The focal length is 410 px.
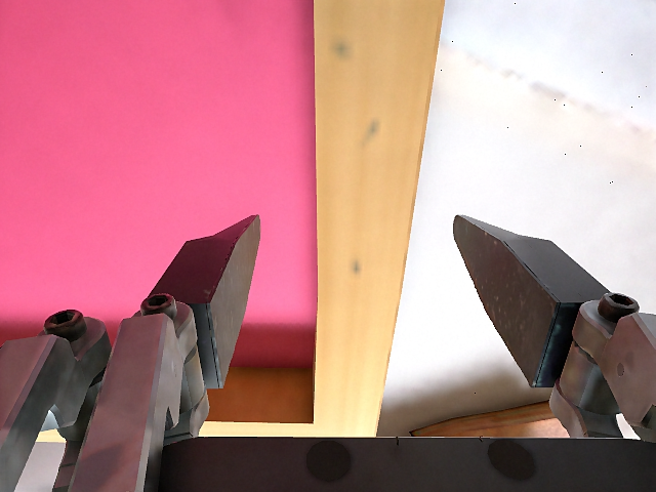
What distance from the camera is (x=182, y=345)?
0.213 ft

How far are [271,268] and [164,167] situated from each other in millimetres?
63

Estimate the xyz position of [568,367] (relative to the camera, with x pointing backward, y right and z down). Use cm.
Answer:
(-7.2, 4.2, 2.1)

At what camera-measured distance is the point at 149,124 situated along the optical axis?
0.493 ft

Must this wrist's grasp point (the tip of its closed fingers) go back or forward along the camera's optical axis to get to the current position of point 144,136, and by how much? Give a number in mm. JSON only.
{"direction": "forward", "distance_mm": 21}

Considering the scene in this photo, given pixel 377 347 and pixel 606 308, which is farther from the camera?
pixel 377 347

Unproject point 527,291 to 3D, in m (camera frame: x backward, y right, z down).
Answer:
(-0.084, 0.041, 0.009)

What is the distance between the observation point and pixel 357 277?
151 mm

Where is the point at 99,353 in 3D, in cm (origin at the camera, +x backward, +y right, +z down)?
(-6.3, -3.5, 1.6)

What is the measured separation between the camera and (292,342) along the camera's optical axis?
0.725 ft

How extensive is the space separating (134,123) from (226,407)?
0.476 feet

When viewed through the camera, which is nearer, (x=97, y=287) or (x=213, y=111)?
(x=213, y=111)

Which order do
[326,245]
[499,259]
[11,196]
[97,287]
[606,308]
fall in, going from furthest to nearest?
[97,287] → [11,196] → [326,245] → [499,259] → [606,308]

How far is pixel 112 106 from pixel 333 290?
10.4 centimetres

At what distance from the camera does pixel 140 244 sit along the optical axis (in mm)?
184

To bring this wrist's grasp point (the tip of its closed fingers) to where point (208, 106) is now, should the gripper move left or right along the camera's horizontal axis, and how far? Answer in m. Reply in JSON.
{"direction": "left", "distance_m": 0.052}

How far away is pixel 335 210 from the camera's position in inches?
5.28

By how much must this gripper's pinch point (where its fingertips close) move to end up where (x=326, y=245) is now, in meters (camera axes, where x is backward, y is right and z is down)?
(-0.010, -0.010, 0.008)

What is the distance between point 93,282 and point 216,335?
152 mm

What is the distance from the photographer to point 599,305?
0.224ft

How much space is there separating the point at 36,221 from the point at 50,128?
0.048m

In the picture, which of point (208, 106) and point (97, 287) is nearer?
point (208, 106)

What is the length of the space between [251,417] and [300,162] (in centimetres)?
13.4

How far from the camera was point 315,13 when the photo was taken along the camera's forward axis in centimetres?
10.1

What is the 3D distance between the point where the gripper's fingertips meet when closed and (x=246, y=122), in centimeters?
5.6

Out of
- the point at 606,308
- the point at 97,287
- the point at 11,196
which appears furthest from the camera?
the point at 97,287

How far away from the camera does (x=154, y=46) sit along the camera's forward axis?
0.134m
